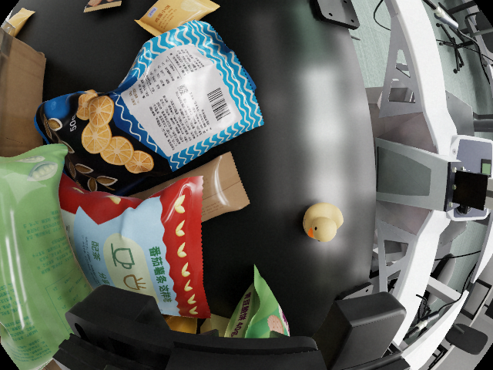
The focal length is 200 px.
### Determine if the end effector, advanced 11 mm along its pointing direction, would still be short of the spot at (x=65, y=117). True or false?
true

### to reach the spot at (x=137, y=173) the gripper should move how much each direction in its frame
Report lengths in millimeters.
left: 100 / up: 117 / forward: 59

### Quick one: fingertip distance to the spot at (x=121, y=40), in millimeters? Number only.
320

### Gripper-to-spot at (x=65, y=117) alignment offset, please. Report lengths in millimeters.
left: 165 / up: 173

